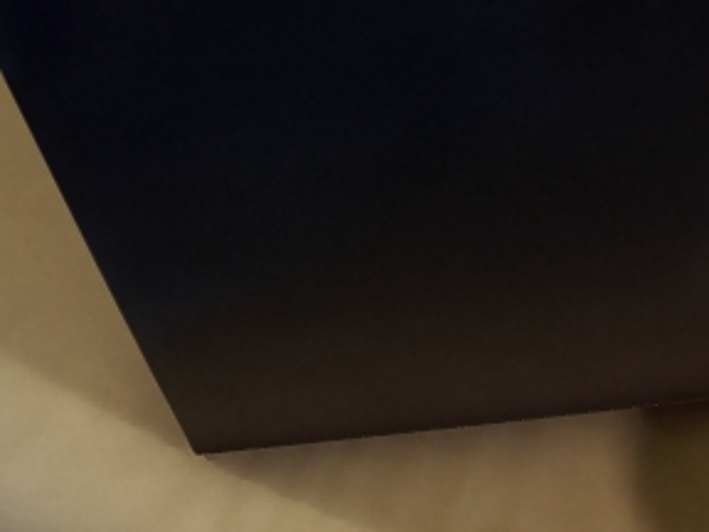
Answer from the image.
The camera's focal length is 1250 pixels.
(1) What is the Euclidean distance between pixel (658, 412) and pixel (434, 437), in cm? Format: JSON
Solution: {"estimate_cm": 3.3}
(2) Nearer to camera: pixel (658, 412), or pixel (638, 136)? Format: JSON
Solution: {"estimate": "pixel (638, 136)"}
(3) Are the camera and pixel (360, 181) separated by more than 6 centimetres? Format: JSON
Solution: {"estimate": true}
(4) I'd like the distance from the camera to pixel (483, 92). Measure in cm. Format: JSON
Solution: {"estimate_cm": 11.5}
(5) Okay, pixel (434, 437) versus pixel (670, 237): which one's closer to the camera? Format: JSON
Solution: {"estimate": "pixel (670, 237)"}
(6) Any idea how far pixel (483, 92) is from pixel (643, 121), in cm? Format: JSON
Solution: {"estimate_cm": 1.7}
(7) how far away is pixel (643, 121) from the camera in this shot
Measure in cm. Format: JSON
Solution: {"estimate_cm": 12.1}
